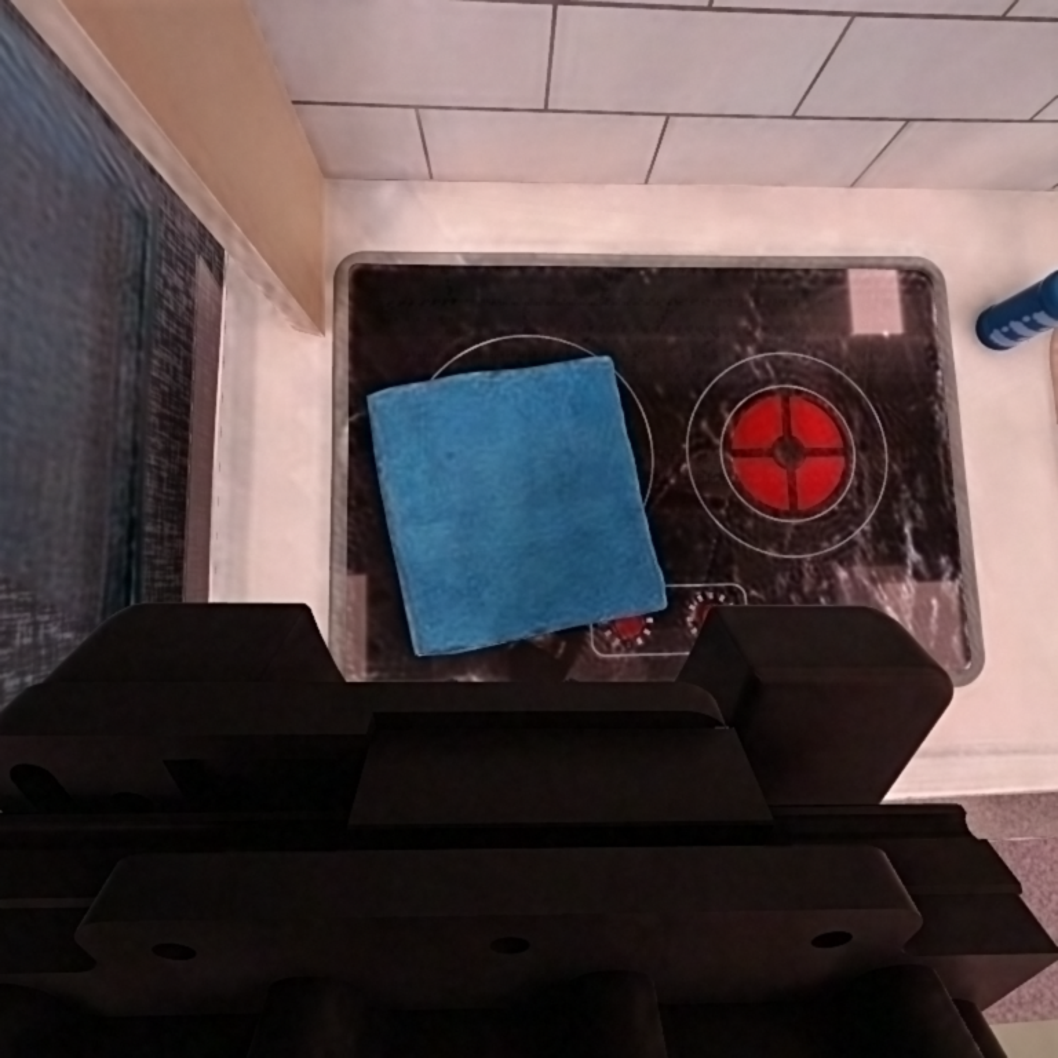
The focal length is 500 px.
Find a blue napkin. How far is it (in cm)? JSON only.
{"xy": [473, 558], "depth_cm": 20.1}
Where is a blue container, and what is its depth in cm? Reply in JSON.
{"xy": [1020, 312], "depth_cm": 21.3}
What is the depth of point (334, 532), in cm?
20.6
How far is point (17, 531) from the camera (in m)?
0.21
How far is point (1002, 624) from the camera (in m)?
0.22
